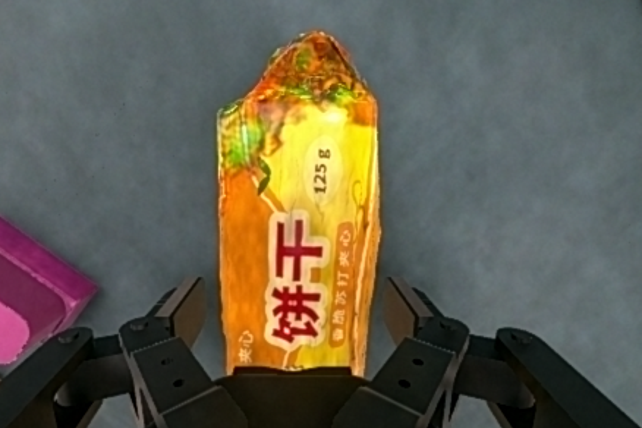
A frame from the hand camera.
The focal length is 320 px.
<question>find the forward offset of the spot at <534, 326> from the fingertips along the gripper's pointing direction
In cm, please.</question>
<answer>roughly 2.1cm</answer>
<question>Looking at the image, is the spot at <534, 326> situated on the gripper's left or right?</question>
<answer>right</answer>
<question>Still short of the spot at <94, 217> after the jaws advance 5cm straight ahead?</question>
<answer>nope</answer>
<question>State the lateral offset of the spot at <94, 217> with respect to the gripper tips. In cm, please.</question>
<answer>left: 10.3cm</answer>
